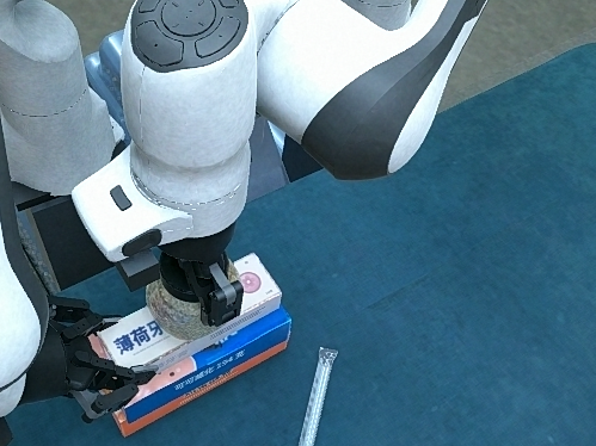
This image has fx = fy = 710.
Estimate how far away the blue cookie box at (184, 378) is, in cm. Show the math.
True span ≈ 21.0 cm
Edges: (123, 414), (290, 317)
Span in the image = √((290 - 123)² + (414 - 317)²) = 193 px
Depth = focal length × true span / span in the image = 710 × 21.0 / 193 = 77.3 cm
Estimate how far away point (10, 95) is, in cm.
82.6
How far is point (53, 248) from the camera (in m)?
1.050
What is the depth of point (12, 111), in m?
0.853
